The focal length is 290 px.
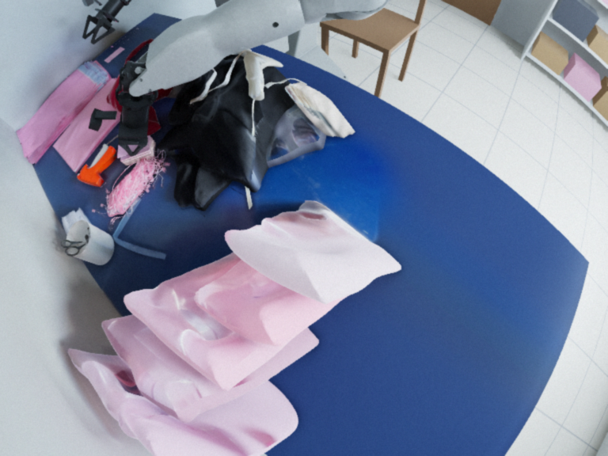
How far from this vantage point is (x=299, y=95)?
53.9 centimetres

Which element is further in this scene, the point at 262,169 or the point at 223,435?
the point at 262,169

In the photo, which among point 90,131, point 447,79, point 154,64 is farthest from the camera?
point 447,79

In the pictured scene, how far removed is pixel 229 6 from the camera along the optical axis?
36.1 centimetres

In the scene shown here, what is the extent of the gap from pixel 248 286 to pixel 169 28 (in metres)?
0.468

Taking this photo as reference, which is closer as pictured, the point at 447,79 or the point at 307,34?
the point at 307,34

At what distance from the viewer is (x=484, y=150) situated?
1.460 metres

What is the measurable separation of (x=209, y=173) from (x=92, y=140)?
43.8 cm

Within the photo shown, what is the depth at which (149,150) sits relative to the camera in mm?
598

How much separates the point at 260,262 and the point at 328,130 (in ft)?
1.323

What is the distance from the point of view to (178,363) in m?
0.292

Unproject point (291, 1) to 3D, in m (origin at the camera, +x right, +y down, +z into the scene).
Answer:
(-0.020, -0.361, 0.362)

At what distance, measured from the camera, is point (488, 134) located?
4.924ft

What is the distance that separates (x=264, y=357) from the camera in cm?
31.2

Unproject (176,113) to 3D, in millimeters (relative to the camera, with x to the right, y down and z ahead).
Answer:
(-322, -288, 637)

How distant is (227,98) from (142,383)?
0.524 meters

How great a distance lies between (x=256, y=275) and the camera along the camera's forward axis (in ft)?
1.213

